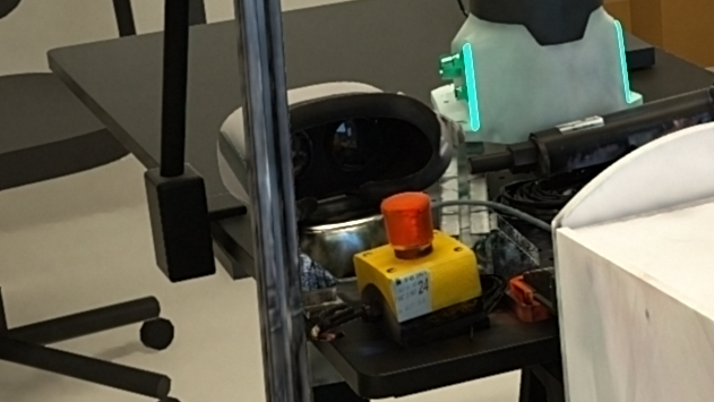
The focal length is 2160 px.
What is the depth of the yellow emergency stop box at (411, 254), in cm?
162.4
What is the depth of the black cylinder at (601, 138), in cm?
188.4
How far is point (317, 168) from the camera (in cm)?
182.8
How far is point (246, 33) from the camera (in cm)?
163.0
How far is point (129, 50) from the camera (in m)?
2.60
